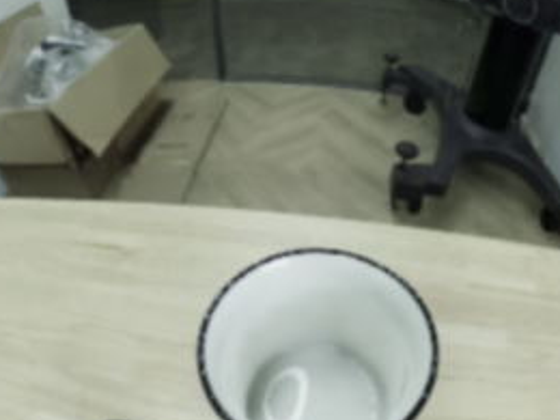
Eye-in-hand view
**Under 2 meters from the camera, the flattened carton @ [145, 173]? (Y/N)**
Y

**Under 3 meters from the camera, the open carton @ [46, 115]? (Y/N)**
Y

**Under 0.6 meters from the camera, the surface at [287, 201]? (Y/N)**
N

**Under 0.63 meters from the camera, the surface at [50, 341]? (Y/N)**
Y

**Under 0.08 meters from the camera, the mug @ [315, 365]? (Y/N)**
N

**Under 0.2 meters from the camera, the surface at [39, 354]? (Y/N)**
N

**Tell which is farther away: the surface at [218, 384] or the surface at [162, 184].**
The surface at [162, 184] lies farther out.

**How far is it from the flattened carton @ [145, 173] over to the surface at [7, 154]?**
Around 0.64 meters.

